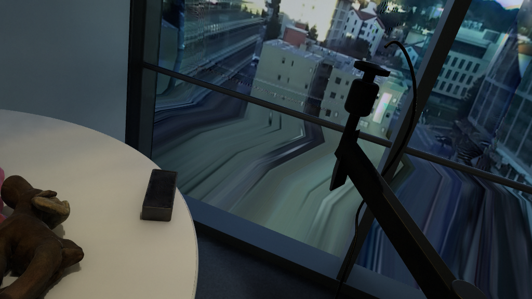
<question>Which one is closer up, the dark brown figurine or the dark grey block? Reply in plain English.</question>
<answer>Of the dark brown figurine and the dark grey block, nearest the camera position is the dark brown figurine.</answer>
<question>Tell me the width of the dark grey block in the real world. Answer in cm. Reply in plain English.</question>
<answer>The width of the dark grey block is 5.1 cm.</answer>
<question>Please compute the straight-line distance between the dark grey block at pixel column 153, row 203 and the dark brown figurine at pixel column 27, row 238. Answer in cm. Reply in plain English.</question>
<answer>The distance separating the dark grey block at pixel column 153, row 203 and the dark brown figurine at pixel column 27, row 238 is roughly 18.6 cm.</answer>
